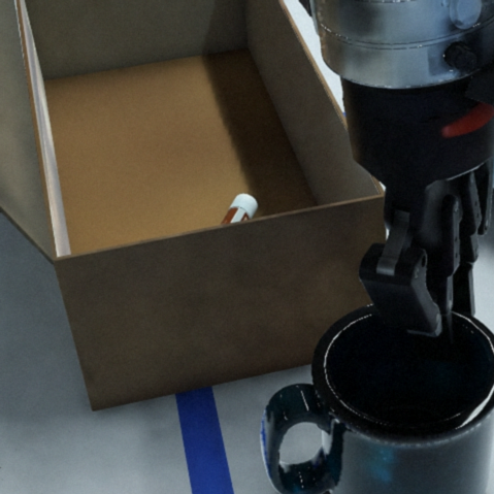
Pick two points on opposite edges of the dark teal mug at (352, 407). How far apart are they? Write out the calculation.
True size ≈ 11.7 cm
Edges: (275, 393), (493, 434)
Apparent size = √((493 - 275)² + (434 - 393)²) = 222 px
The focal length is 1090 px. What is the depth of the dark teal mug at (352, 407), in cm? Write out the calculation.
Depth = focal length × true size / apparent size = 1090 × 11.7 / 222 = 57.4 cm
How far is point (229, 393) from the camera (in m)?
0.692
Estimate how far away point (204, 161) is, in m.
0.874
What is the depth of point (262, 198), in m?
0.835
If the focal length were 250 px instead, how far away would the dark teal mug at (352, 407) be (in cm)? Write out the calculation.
Depth = focal length × true size / apparent size = 250 × 11.7 / 222 = 13.2 cm
